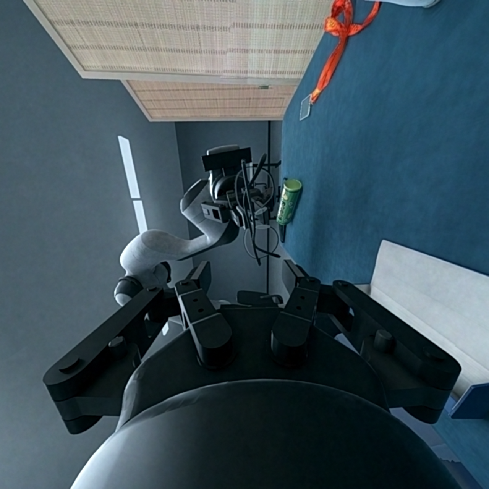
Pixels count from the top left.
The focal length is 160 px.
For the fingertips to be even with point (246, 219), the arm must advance 5.3cm.
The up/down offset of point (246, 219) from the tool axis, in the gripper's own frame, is 4.1cm up.
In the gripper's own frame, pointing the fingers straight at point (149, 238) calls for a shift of 28.4cm to the left and 5.1cm down.
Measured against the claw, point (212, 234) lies left.
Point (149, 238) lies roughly 44.0cm from the fingertips.
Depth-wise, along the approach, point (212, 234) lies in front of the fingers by 29.3cm.
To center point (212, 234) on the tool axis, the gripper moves 8.7cm to the left and 3.0cm down.
